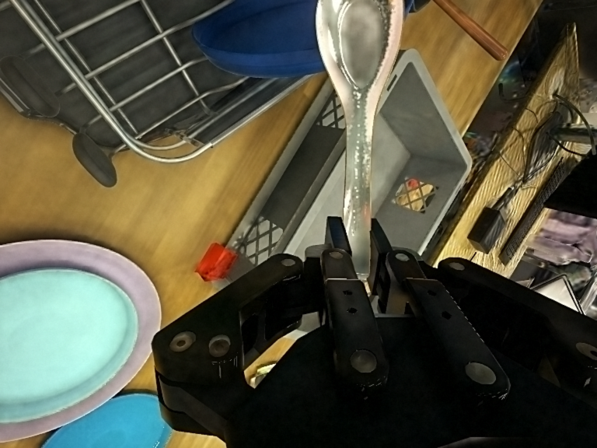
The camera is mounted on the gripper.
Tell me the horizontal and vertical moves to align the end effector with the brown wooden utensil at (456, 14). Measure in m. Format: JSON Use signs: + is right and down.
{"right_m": 0.136, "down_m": -0.127}
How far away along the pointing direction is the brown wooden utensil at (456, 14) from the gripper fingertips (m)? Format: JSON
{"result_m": 0.241}
